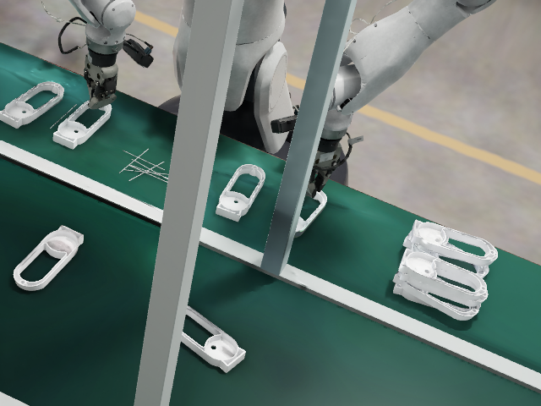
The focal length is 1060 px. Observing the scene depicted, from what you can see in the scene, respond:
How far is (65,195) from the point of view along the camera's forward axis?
6.955ft

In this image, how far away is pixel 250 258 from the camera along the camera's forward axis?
2.065 metres

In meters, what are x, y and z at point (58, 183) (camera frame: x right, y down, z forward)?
(-0.429, -0.038, 2.143)

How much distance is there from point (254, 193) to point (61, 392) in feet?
2.102

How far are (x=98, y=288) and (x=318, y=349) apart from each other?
0.419 m

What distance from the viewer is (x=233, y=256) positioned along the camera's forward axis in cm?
206.5

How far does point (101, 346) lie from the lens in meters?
1.848

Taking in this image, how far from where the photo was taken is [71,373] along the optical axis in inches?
70.60

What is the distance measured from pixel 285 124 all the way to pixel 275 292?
33.5cm

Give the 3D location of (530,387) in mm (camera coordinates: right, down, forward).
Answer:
(479, 340, 1951)

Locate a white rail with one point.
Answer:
(353,305)

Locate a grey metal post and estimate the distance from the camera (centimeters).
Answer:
(325, 44), 170.9 centimeters

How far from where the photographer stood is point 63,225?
6.746 ft

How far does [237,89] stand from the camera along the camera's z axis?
233.1 cm

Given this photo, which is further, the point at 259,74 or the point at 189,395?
the point at 259,74

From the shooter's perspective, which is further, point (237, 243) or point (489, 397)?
point (237, 243)

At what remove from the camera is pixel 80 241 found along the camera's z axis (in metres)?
2.018

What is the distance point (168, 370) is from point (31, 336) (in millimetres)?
453

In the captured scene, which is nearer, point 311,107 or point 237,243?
point 311,107
